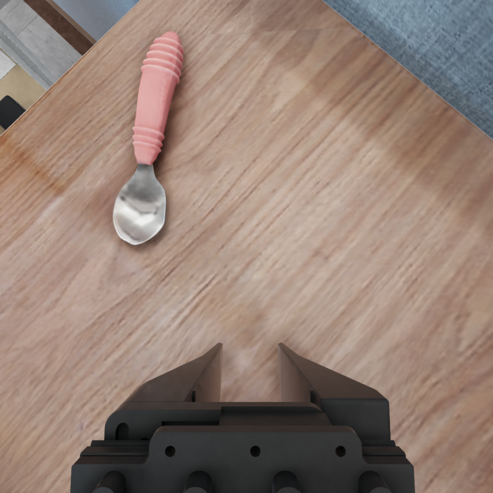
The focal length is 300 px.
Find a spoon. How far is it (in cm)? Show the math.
Pixel: (146, 218)
Edges: (135, 245), (158, 37)
Size in the image = √((158 - 135)² + (245 - 37)²) = 209 px
Physical size ≈ 12.5 cm
Depth = focal length × physical size / size in the image = 300 × 12.5 / 209 = 17.9 cm
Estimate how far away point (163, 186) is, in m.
0.19
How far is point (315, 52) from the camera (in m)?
0.20
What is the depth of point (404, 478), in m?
0.07
